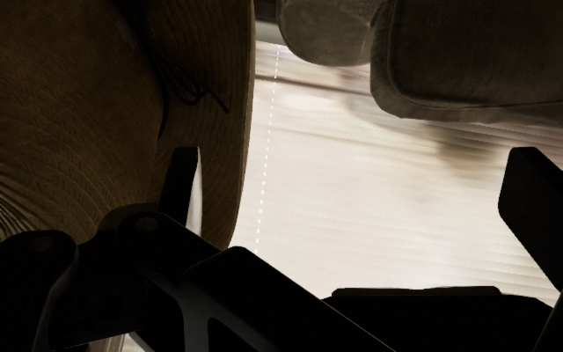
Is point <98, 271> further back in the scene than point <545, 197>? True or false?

False

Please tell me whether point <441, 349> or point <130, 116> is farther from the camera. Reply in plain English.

Depth comparison of point <441, 349> and point <130, 116>: the farther is point <130, 116>.

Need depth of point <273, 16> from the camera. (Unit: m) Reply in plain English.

Point <273, 16> is at a depth of 1.25m.

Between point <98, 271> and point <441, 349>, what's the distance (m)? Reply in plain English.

Taking depth into account, point <98, 271> and point <441, 349> are 0.06m apart.

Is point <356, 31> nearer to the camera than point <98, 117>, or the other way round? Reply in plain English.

Between point <98, 117> and point <356, 31>, the one closer to the camera is point <98, 117>.

